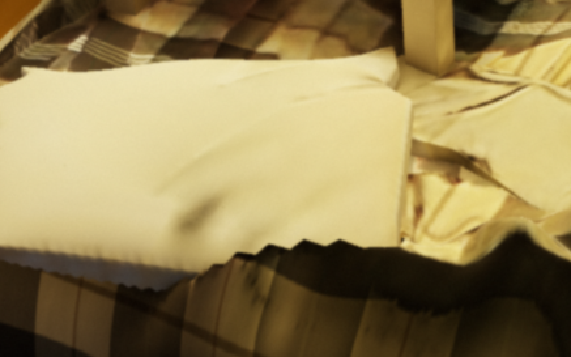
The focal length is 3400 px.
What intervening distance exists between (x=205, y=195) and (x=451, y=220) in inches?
13.00

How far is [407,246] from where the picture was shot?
4.24 m

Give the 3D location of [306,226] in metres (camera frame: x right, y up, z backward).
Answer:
(0.026, -0.061, -4.297)

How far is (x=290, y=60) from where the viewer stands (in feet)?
14.94

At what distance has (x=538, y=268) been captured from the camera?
4.14 meters

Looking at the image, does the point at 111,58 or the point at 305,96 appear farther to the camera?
the point at 111,58

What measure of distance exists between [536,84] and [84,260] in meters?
0.69

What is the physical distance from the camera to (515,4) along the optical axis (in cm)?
480.8

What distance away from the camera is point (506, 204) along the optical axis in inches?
173.07

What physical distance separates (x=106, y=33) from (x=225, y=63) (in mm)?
328

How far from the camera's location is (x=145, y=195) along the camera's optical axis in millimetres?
4311

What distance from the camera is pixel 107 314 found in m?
4.37

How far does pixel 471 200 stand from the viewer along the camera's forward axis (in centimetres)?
442.0

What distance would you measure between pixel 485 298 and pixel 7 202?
25.41 inches

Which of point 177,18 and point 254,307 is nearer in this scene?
point 254,307

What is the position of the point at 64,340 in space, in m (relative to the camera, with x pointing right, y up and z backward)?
(-0.286, -0.210, -4.407)
